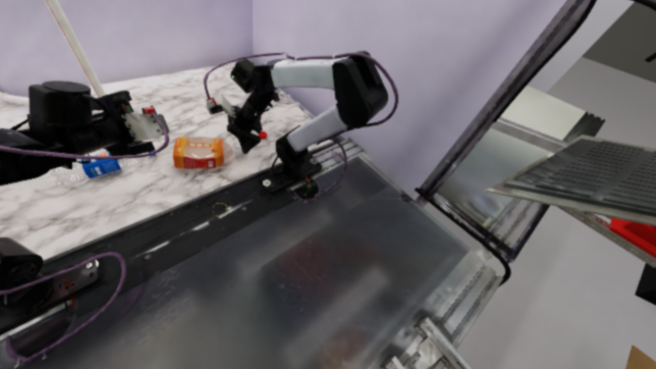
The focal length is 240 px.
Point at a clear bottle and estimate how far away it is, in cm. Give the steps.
Position in the image: (188, 150)
Endpoints: (173, 152), (235, 152)
Size in pixels = 235 - 173 = 62 px
True size: about 17.5 cm
Distance = focal length * true size / size in pixels = 240 * 17.5 / 62 = 67.7 cm
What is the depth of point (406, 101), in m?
0.71
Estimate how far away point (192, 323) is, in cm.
47.8
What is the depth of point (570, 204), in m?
0.40
